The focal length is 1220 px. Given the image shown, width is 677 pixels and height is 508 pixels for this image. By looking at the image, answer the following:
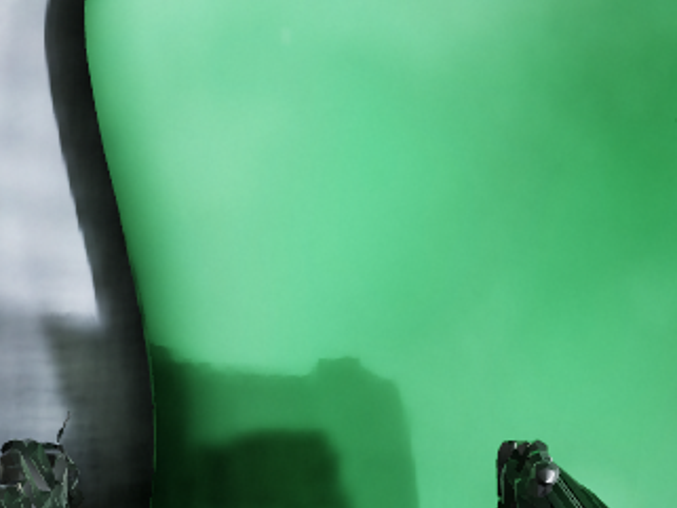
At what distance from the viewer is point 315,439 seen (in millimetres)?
105

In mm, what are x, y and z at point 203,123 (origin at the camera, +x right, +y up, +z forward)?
(-10, 10, 93)

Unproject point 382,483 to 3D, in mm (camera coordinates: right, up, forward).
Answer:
(4, -20, 109)

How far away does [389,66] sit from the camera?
102mm

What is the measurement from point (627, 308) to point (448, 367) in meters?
0.019

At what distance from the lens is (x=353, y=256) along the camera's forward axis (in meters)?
0.102

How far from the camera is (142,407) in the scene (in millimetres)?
106

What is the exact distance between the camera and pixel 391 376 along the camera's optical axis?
0.107 metres

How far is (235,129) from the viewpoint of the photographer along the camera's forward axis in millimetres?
95

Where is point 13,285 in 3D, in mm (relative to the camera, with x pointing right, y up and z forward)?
(-27, -3, 99)

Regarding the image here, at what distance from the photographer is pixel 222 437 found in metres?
0.100

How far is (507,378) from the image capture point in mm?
112

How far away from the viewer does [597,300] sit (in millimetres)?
114
